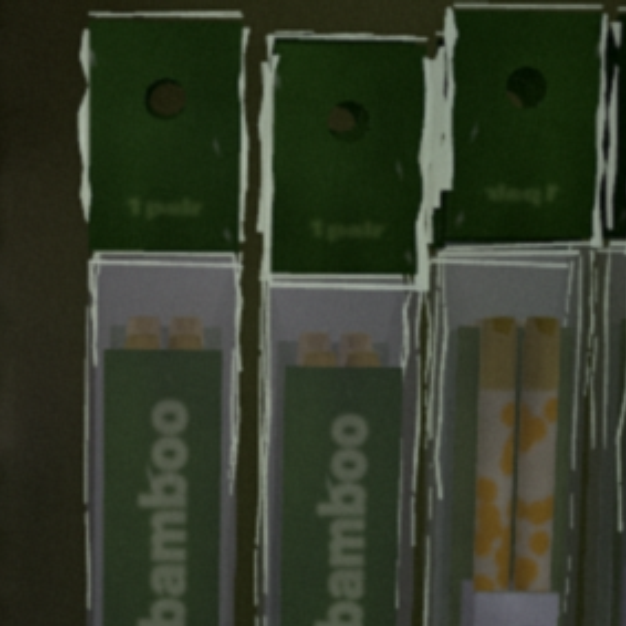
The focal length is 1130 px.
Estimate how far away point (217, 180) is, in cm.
17.9
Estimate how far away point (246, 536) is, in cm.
20.6
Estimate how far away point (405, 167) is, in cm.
18.0
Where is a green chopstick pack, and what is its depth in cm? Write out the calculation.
Location: (178, 476)
Edge pixels: (84, 446), (236, 449)
Span in the image = √((236 - 84)² + (449 - 446)²) = 152 px
Physical span ≈ 2.4 cm
Depth = focal length × physical span / span in the image = 1130 × 2.4 / 152 = 17.8 cm
